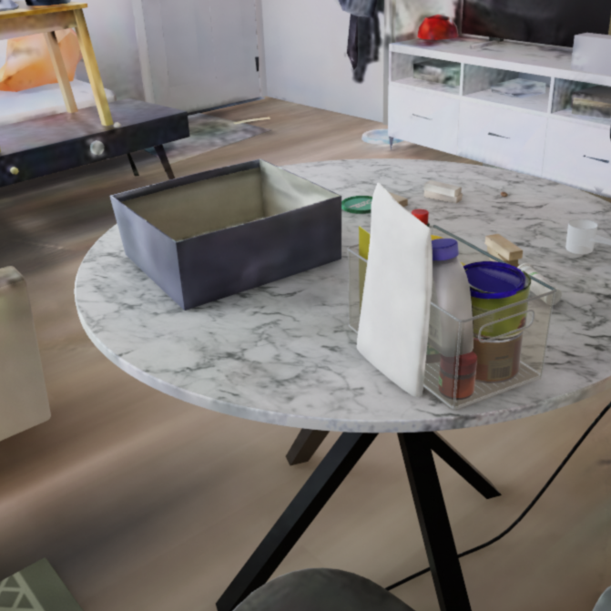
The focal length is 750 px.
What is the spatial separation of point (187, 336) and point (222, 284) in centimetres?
12.7

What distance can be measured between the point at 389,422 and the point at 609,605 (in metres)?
0.310

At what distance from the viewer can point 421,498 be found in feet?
4.814

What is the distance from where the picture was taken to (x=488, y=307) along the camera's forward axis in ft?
2.988

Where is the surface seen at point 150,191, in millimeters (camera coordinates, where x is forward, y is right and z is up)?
(1348, -279, 205)

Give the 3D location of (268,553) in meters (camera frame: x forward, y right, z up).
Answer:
(1.515, -0.075, -0.499)

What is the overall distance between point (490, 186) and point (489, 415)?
82.1 centimetres

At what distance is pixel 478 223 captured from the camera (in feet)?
4.697

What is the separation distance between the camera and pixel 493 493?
1828 mm

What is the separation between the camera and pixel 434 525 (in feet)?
4.799

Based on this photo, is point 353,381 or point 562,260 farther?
point 562,260

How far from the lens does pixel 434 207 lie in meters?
1.516

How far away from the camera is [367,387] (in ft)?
3.170

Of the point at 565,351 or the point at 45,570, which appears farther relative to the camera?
the point at 45,570

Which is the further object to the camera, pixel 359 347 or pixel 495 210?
pixel 495 210

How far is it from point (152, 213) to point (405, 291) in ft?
2.051

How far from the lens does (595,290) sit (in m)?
1.177
